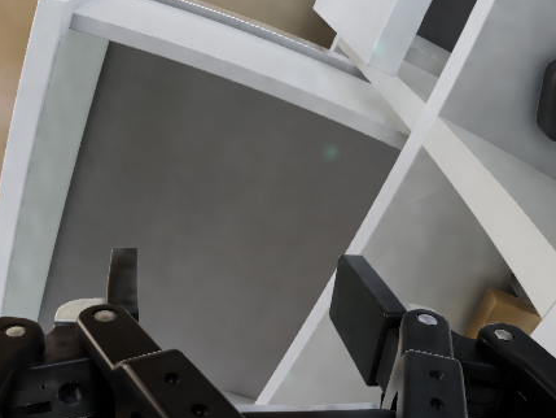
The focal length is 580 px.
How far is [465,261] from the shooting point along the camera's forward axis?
0.375 meters

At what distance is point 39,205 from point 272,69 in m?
0.225

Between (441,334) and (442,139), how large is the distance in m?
0.208

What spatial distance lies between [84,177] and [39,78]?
0.983 feet

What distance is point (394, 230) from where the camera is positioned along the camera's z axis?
14.22 inches

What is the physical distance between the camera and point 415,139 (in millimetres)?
345

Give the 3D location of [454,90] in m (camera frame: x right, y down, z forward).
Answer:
(0.103, -0.070, 0.321)

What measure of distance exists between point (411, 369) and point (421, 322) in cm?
2.8

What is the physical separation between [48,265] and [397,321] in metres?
0.605

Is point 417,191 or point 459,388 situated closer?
point 459,388

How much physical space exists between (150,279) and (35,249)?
0.664 feet

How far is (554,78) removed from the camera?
302mm

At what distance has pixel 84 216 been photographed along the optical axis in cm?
64.3

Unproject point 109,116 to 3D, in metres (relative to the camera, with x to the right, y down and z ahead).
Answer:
(-0.175, -0.102, 0.590)

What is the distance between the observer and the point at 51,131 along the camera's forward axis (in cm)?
40.2

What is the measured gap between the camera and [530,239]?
21.4 centimetres

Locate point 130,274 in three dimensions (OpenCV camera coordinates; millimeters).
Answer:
(-36, 16, 137)

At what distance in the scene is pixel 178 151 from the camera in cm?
61.5

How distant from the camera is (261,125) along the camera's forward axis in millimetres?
609
